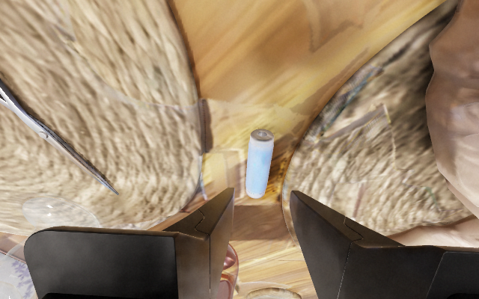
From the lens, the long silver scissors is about 129 mm away.
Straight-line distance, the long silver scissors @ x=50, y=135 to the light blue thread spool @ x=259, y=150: 145 mm.
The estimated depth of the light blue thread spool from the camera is 119 mm.
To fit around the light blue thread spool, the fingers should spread 16 mm.
